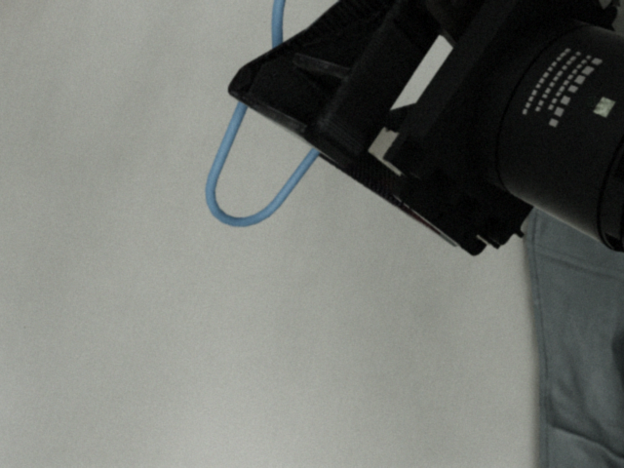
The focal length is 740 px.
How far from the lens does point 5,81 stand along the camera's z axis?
1.798ft

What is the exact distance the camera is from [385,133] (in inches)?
8.93

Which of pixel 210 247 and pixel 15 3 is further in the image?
pixel 15 3

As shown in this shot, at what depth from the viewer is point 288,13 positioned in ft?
1.876

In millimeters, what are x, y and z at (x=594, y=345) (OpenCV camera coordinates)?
(185, 73, 491)

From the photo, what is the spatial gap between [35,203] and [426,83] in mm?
295

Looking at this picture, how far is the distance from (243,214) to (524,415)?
0.753 ft

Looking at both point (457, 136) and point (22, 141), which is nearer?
point (457, 136)

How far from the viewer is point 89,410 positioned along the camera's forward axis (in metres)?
0.476

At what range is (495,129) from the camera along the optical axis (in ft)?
0.726

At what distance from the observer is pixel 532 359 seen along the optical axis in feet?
1.616

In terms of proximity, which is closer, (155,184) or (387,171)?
(387,171)

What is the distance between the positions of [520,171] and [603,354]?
31.2 cm

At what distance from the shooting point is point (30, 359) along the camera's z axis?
1.591 feet

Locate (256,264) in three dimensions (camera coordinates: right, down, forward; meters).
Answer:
(-0.038, 0.021, 0.508)

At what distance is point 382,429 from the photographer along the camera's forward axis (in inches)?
18.75

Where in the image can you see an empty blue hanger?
(219, 156)

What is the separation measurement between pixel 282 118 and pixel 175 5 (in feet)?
1.208
